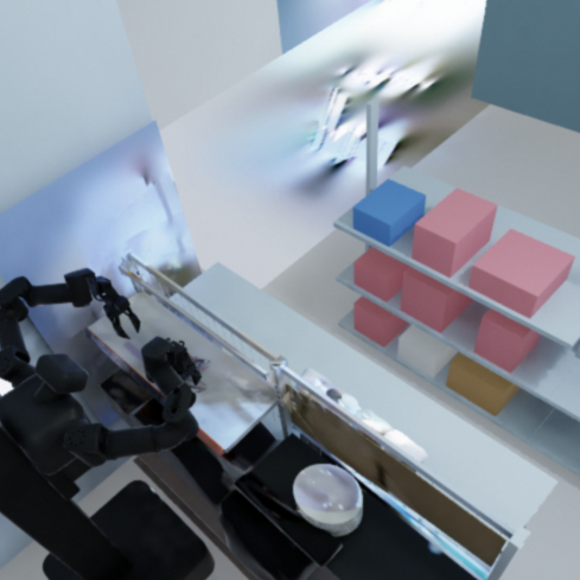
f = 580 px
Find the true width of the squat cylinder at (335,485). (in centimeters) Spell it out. twenty-three centimetres
